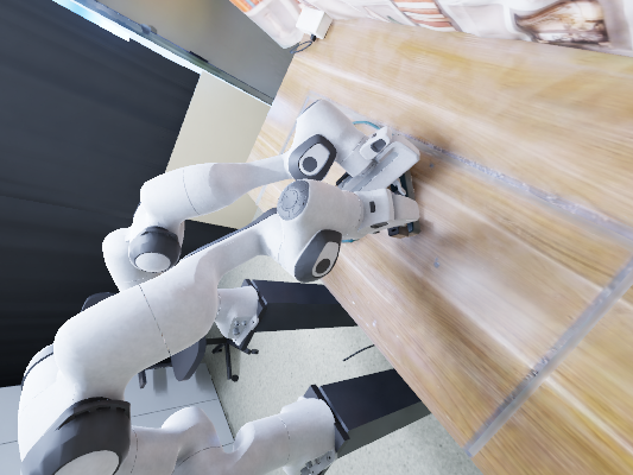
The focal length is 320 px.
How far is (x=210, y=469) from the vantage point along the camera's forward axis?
616 mm

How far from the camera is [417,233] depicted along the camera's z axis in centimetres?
75.5

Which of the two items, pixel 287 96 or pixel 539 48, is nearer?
pixel 539 48

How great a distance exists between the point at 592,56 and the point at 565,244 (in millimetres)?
345

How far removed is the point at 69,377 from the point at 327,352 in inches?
71.60

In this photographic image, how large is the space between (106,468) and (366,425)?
0.68 m

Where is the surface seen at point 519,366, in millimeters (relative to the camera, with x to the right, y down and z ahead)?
(372, 234, 572)

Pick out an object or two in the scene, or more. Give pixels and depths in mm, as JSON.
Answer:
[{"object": "white power outlet box", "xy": [315, 21], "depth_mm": 1129}]

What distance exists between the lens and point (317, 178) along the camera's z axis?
700 mm

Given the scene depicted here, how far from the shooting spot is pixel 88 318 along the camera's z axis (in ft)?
1.34

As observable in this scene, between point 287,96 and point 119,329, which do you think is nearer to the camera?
point 119,329

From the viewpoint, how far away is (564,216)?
1.822 ft

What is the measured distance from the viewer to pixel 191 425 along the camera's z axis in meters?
0.66

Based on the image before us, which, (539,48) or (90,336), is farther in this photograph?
(539,48)

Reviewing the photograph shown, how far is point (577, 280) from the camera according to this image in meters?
0.53

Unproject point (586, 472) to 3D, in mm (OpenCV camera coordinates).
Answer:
(423, 366, 486)

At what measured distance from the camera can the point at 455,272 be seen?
684 millimetres

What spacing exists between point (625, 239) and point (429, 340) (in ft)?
1.29
